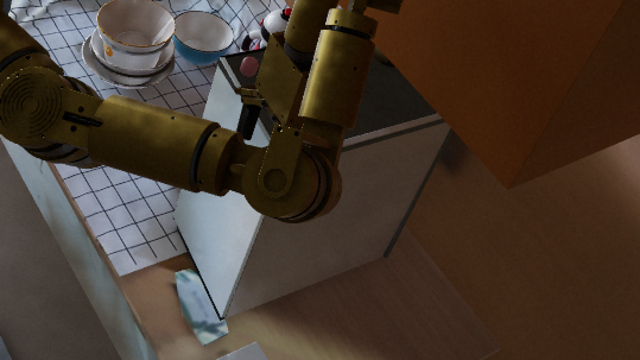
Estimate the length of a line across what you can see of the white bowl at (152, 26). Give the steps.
True size ≈ 15.3 cm
Edge pixels: (97, 24), (175, 24)
Apparent size = 175 − 97 = 78 px
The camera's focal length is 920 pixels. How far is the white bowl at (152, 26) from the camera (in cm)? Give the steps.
Distance from the camera = focal length × true size ÷ apparent size = 920 × 15.3 ÷ 78 = 180.5 cm
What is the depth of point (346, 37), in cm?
104.2
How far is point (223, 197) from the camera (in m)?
1.469
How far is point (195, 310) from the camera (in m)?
1.564
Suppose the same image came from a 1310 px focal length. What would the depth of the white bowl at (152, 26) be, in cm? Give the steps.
Distance from the camera = focal length × true size ÷ apparent size = 1310 × 15.3 ÷ 78 = 257.0 cm
